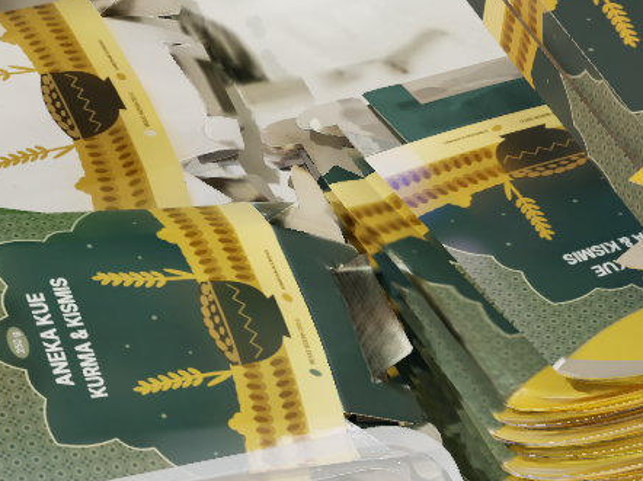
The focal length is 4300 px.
[request] Is point (220, 121) in excess of 1.2 metres from the lens? (Y/N)
[reply] Y
[request] how far away is point (621, 302) from the camera in this shot
[reply] 1.9 metres
[request] Has point (424, 355) got more than 3 metres of space between it and the camera? (Y/N)
[reply] N
[request] Say the depth of point (117, 355).
[reply] 1.8 metres
[request] Give the 3D distance separating point (424, 355) and point (621, 302).
[reply] 0.1 metres
[request] Point (124, 25) or point (253, 429), farther from camera?
[reply] Point (124, 25)
[request] Give an estimate of the distance between point (253, 429) and point (124, 25).
[reply] 0.3 metres
